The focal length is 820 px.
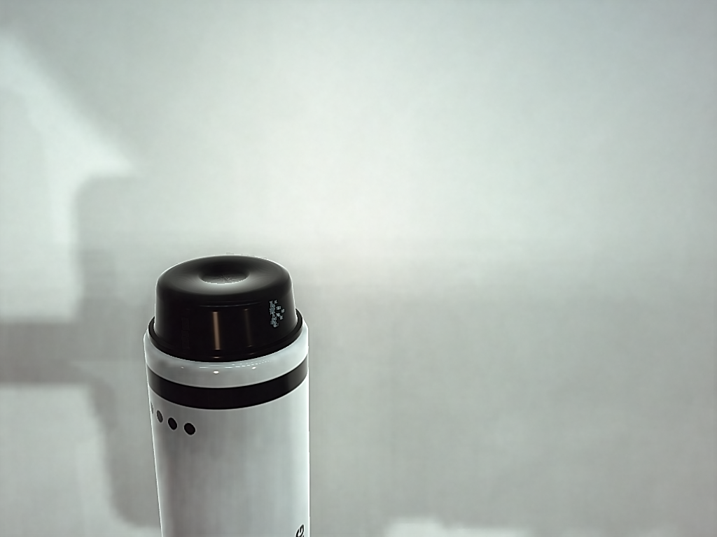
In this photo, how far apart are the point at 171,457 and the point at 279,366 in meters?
0.014

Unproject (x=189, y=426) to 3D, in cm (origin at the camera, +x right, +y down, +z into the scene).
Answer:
(-1.5, 1.4, 7.4)

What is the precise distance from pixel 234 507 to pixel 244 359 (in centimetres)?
1.5

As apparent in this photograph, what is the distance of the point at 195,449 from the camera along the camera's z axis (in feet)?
0.245

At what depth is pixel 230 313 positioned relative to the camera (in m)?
0.071

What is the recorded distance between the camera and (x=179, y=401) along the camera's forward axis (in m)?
0.074

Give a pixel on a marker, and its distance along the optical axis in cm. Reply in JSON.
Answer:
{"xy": [204, 385], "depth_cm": 7.2}

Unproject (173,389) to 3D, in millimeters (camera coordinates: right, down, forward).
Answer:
(-16, 11, 73)

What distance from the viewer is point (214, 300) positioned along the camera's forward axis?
71 mm

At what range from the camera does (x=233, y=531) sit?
78mm

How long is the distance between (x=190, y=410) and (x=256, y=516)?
0.50 inches

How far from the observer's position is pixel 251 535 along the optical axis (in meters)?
0.078

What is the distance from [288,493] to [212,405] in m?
0.013

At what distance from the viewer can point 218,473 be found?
7.5 centimetres

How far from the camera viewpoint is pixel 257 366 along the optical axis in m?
0.073
